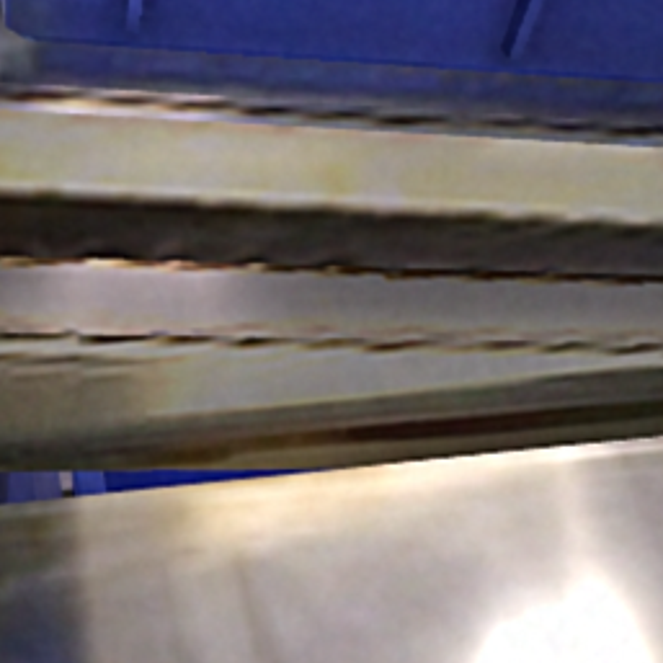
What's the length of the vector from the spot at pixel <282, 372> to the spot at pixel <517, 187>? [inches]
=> Best guess: 2.8 in.
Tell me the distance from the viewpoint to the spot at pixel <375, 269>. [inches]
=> Estimated at 12.4 in.
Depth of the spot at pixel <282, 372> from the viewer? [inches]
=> Roughly 11.5 in.
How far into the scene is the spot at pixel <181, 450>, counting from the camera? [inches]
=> Depth: 11.8 in.
